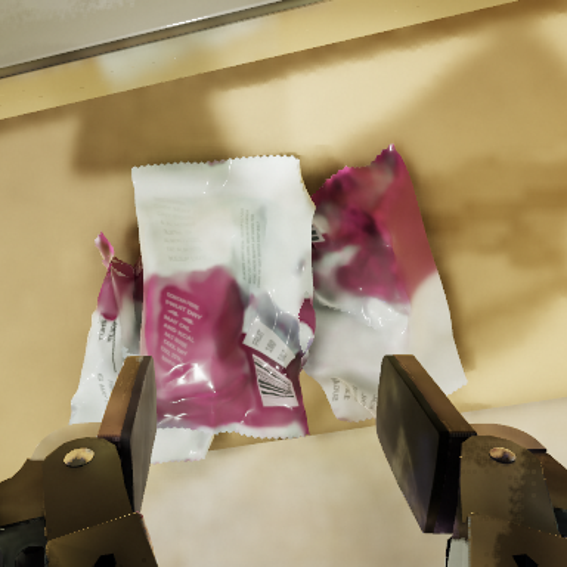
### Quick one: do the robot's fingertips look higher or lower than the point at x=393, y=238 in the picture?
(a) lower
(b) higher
a

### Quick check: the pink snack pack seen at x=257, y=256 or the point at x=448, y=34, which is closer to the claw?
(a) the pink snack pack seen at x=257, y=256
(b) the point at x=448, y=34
a

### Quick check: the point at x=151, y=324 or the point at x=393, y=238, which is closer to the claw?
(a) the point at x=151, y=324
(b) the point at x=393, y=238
a

